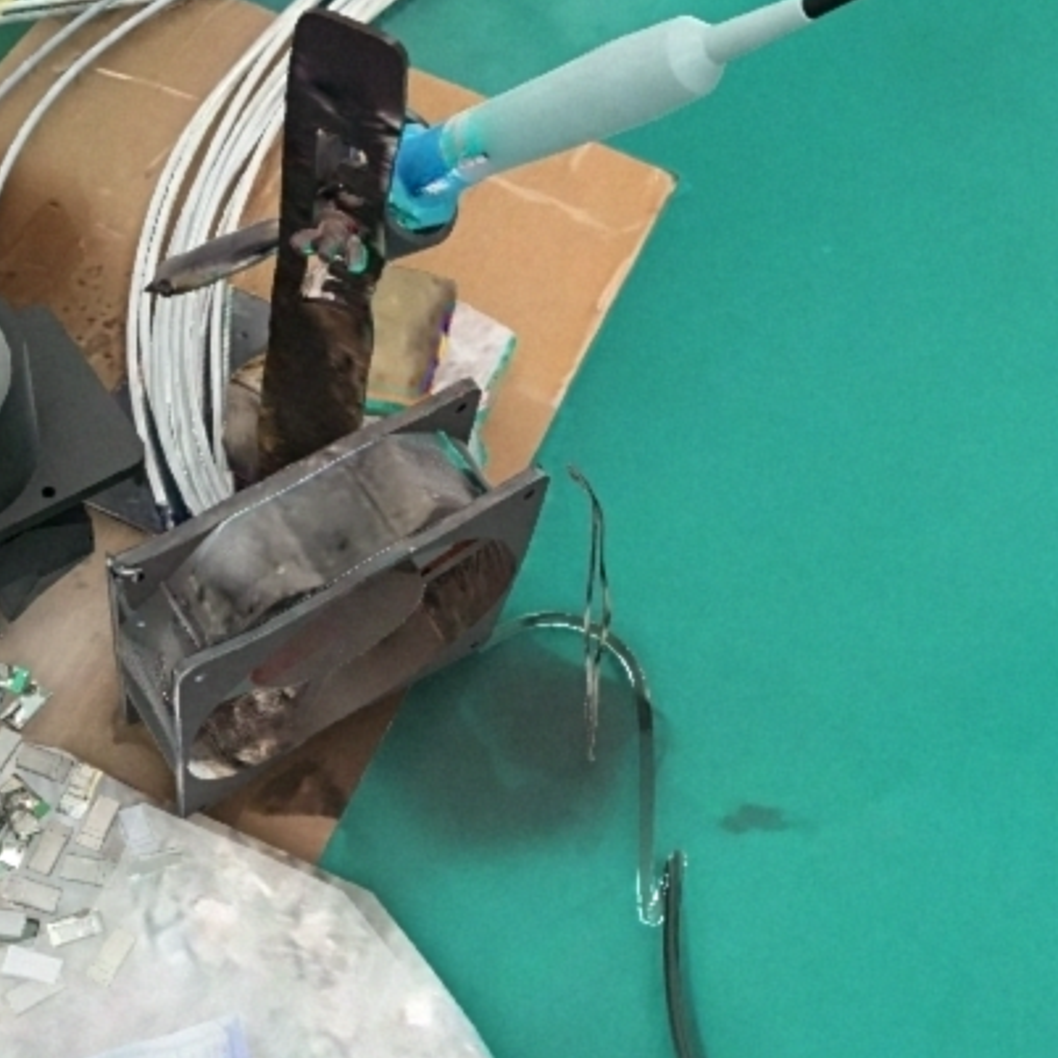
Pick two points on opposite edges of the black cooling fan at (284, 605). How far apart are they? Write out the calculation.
Physical span ≈ 12.9 cm
Opposite edges: (121, 701), (492, 485)
Span in pixels = √((492 - 121)² + (701 - 485)²) = 429 px
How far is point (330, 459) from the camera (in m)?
0.466
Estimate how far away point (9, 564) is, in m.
0.480
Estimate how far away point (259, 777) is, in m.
0.540
